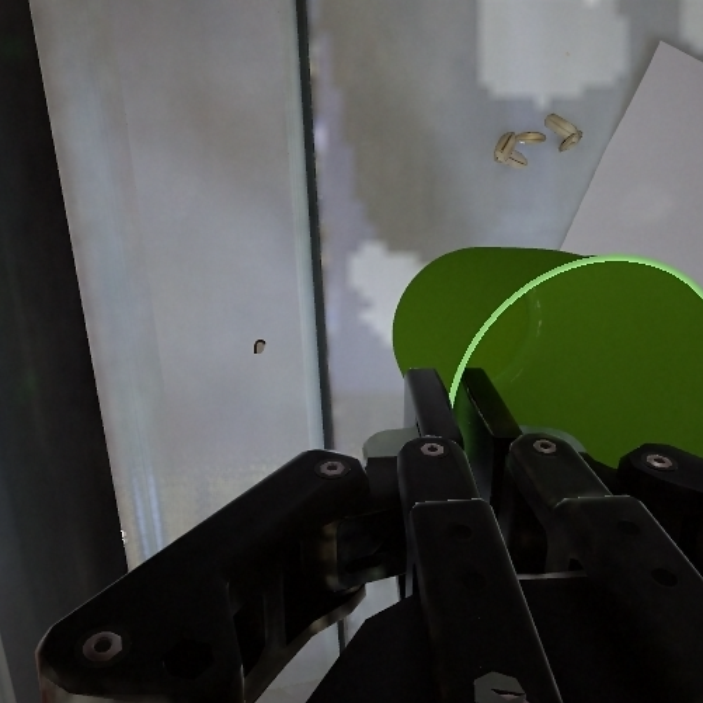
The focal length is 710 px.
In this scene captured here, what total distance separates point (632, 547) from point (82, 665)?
69mm

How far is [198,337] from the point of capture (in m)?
0.262

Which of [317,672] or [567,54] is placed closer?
[567,54]

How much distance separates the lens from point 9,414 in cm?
38.1

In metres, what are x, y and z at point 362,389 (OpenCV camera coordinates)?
(0.004, 0.015, 0.281)

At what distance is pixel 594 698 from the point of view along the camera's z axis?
0.258 ft

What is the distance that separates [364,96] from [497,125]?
5.0 cm

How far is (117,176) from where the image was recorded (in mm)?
239

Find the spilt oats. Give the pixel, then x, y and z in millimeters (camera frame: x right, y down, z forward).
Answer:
(507, 148), at (57, -74, 258)

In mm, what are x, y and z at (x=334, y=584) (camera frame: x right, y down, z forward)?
(-3, 40, 121)

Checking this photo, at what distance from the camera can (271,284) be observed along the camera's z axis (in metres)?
0.261

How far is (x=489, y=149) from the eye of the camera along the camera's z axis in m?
0.259

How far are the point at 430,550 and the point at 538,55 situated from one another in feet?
0.701

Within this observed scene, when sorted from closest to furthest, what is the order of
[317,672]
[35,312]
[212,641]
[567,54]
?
[212,641], [567,54], [317,672], [35,312]

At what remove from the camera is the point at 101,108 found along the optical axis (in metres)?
0.232

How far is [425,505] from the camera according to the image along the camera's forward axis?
4.01 inches

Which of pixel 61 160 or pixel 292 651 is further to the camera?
pixel 61 160

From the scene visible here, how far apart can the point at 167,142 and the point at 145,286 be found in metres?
0.051
